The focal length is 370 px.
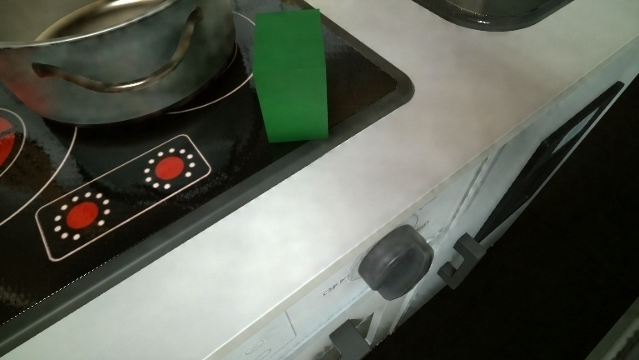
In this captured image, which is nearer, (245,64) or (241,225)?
(241,225)

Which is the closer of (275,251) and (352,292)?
(275,251)

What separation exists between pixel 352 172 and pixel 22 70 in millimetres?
132

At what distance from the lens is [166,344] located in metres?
0.121

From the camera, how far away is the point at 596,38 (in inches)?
7.86

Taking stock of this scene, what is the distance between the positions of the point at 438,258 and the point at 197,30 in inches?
11.68

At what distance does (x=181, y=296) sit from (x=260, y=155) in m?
0.064

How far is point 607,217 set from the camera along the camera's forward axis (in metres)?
0.746

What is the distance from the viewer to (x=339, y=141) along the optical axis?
0.165 meters

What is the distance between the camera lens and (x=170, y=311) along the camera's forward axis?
0.127 meters

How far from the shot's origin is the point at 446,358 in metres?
0.614

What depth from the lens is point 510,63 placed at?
0.191 metres

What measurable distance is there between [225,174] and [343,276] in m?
0.084

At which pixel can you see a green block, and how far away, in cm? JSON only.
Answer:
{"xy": [297, 38], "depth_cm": 14.1}

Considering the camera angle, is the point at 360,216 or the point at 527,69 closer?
the point at 360,216

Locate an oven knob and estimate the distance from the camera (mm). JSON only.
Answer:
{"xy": [409, 258], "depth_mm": 191}

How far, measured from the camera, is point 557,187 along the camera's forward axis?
2.597 feet

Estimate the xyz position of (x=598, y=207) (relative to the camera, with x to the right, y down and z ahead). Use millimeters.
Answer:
(575, 57, 759)

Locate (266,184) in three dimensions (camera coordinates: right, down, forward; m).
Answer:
(-0.022, 0.002, 0.152)
